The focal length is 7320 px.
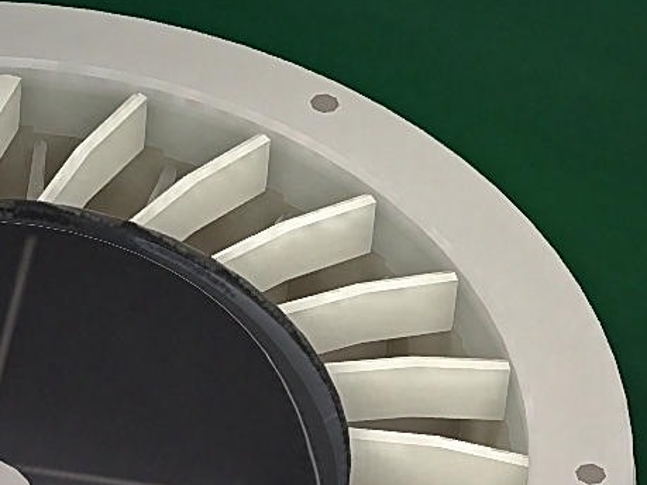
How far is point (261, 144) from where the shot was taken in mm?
836

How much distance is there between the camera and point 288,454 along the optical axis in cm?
79.5

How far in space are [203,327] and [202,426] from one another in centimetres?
1.6

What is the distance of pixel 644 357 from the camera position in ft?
3.34

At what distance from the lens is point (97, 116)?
2.770 ft

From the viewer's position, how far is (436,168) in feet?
2.73

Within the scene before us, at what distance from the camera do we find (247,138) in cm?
83.9

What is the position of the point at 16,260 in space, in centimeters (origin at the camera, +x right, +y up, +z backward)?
(-3.4, -0.2, -81.5)

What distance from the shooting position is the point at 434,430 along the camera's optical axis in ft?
2.72

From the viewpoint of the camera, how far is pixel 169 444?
0.79m

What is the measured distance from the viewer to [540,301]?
2.677ft

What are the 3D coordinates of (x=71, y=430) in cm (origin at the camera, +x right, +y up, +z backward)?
(-2.7, -2.0, -79.5)

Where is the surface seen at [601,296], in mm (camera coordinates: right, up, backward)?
(39, -8, -1026)
